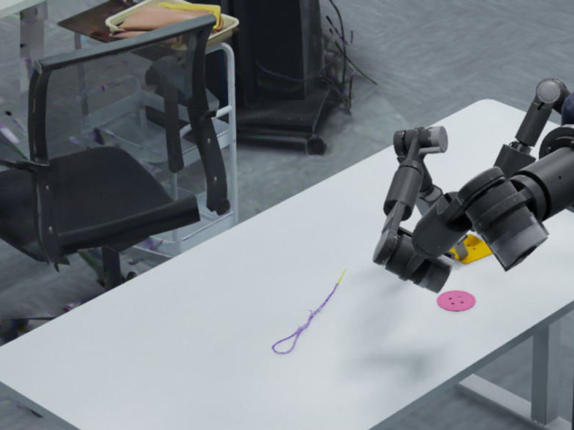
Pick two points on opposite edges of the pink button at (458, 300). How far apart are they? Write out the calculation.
Real span ≈ 8.2 cm
Endpoints: (436, 300), (476, 300)
Span in pixels = 476 - 436 = 40 px
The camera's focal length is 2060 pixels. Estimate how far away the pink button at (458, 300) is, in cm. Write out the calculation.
Depth = focal length * real span / span in pixels = 2060 * 8.2 / 40 = 422.3 cm
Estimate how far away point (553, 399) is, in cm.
516.6
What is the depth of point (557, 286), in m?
4.367
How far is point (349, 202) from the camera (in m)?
4.702
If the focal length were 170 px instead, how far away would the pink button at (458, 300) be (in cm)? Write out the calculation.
Depth = focal length * real span / span in pixels = 170 * 8.2 / 40 = 34.8 cm
